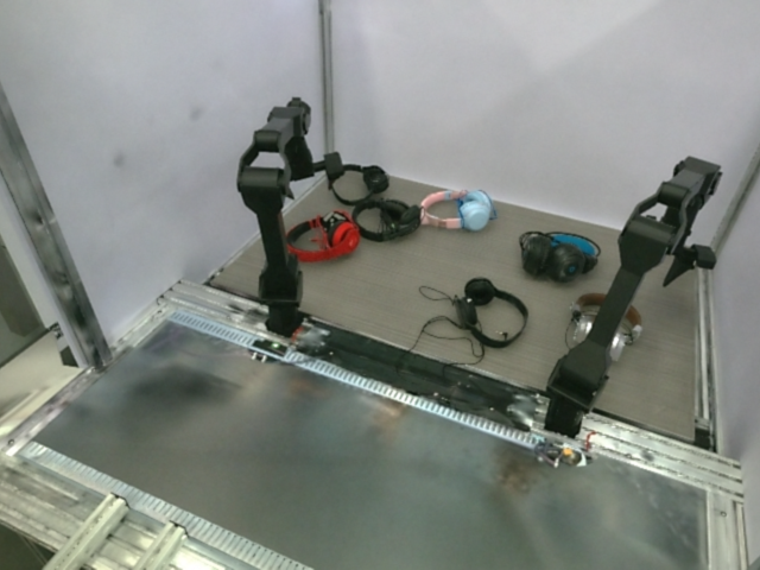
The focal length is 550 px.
The black headphones at column 480, row 290 is approximately 0.15 metres in width.
